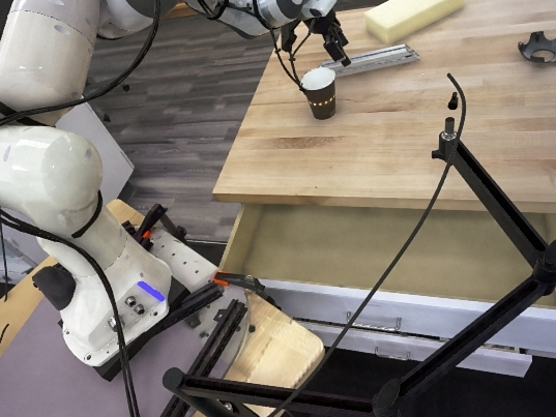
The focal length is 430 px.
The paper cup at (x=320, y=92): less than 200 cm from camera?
Yes.

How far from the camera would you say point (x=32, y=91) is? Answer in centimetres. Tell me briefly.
Point (x=32, y=91) sits about 55 cm away.

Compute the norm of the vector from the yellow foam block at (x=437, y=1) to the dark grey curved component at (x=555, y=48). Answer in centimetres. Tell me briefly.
The distance is about 35 cm.

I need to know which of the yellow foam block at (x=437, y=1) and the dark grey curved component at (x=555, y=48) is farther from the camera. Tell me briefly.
That's the yellow foam block.

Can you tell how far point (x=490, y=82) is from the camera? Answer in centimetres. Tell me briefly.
The depth is 106 cm.

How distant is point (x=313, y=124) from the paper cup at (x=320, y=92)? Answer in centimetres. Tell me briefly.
About 10 cm.

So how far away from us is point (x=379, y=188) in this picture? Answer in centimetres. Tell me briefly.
Somewhere near 94 cm.

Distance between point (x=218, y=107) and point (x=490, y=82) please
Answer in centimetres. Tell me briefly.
204 cm

